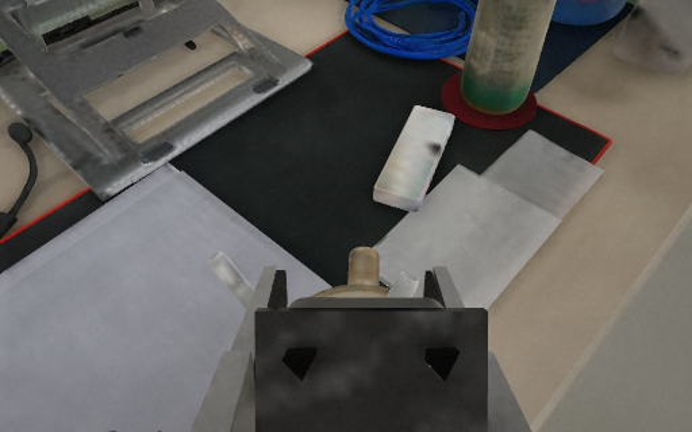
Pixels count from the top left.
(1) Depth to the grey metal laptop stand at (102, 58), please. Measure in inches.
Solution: 16.7 in
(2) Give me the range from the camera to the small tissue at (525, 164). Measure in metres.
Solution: 0.403 m
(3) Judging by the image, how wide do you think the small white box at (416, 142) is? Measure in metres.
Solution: 0.037 m
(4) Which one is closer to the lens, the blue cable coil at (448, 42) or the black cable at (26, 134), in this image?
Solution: the black cable
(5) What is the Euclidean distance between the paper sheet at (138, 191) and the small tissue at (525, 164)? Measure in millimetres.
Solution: 306 mm
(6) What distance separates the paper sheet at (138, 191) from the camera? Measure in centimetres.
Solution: 38.4 cm
